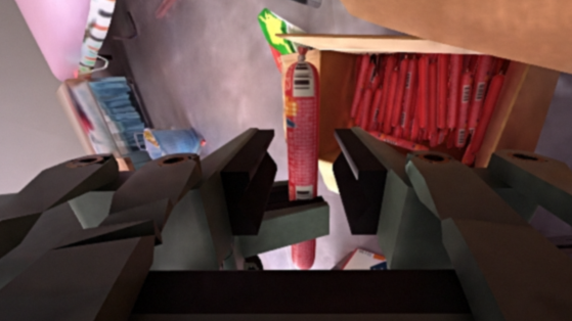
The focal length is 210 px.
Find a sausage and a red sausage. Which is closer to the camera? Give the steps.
Sausage: at (425, 64), depth ≈ 40.4 cm
Red sausage: at (295, 95), depth ≈ 10.0 cm
Compare the depths: 10.0 < 40.4
Closer: red sausage
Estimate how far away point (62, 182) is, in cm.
3.8
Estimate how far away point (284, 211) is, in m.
0.12
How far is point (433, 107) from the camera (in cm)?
42.1
